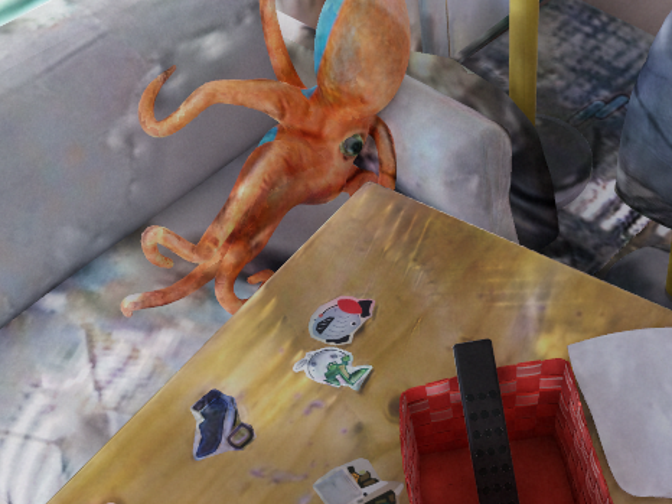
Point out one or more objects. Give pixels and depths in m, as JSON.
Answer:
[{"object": "remote control", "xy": [485, 459], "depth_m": 0.626}]

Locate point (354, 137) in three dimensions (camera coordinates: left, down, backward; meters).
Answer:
(-0.031, -0.187, -1.526)

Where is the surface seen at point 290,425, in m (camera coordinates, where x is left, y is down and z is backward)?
(0.037, 0.140, -0.739)

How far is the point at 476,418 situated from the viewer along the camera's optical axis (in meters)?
0.628

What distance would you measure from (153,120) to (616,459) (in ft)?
3.437

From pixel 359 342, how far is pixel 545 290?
0.556ft

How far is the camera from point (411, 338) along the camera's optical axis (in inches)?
30.73

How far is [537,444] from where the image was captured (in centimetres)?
69.1

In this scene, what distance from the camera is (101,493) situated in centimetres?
72.3

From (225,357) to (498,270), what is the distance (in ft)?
0.831

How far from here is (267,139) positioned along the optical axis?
1.563 metres

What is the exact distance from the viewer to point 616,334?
74.9cm

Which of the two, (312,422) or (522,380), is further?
(312,422)

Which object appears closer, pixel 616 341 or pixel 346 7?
pixel 616 341

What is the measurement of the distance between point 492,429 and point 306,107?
0.966 meters

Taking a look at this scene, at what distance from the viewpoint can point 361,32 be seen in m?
1.404

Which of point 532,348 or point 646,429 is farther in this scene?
point 532,348

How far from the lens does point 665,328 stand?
744 mm
